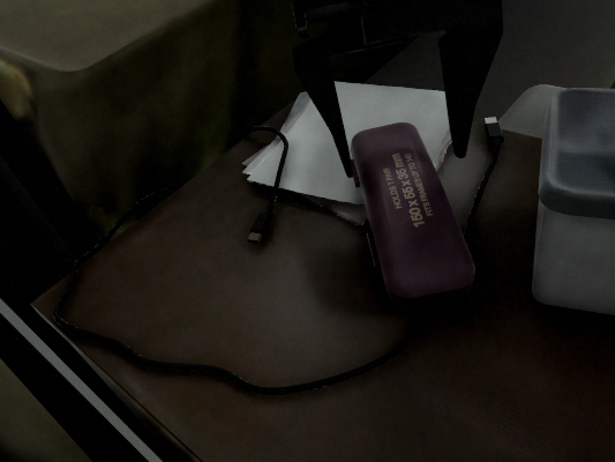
the black charging cable @ column 97, row 247 z-depth (inches) = 14.5
closer to camera (the white paper @ column 299, row 105 vs the surface at column 323, row 187) = surface at column 323, row 187
direct distance the surface at column 139, row 225–the white paper @ column 299, row 105 (inches) = 7.2
viewer distance to the purple glasses case @ column 432, row 251 (inches) = 10.5
closer: the surface at column 537, row 49 or the surface at column 139, row 225 = surface at column 139, row 225
greater camera distance (the surface at column 152, row 89, the surface at column 16, row 306) = surface at column 16, row 306
the purple glasses case @ column 432, row 251 → the black charging cable @ column 97, row 247 length (inches) = 9.6
depth reading for the surface at column 137, row 135 (inches) = 18.9
